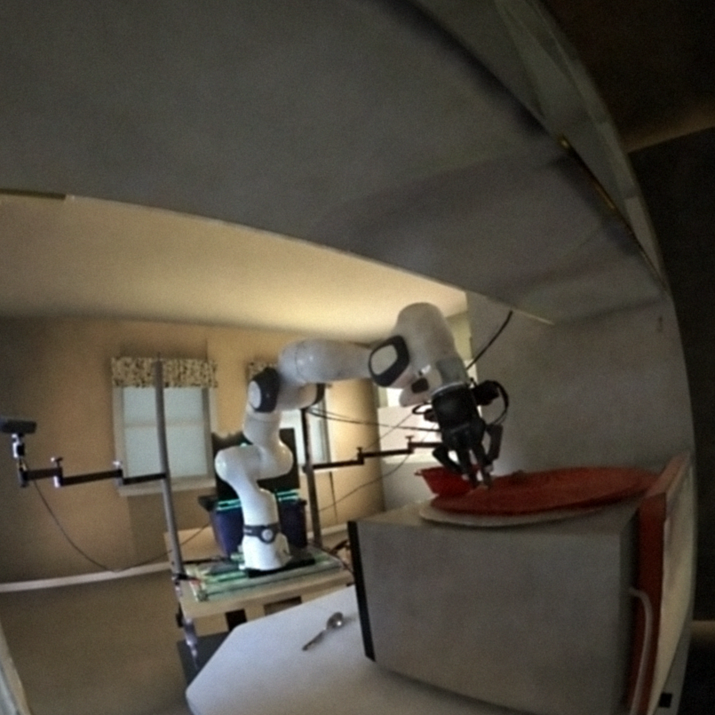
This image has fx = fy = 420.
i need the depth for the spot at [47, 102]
The camera is 7.9 inches from the spot at [47, 102].
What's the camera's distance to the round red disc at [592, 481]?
It's about 24.8 inches away.
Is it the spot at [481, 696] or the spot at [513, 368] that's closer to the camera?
Should be the spot at [481, 696].
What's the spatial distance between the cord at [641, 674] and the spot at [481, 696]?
It comes to 10.3 inches.
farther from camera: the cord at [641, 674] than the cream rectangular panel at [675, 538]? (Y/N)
N
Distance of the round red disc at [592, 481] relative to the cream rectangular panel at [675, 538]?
9.5 inches
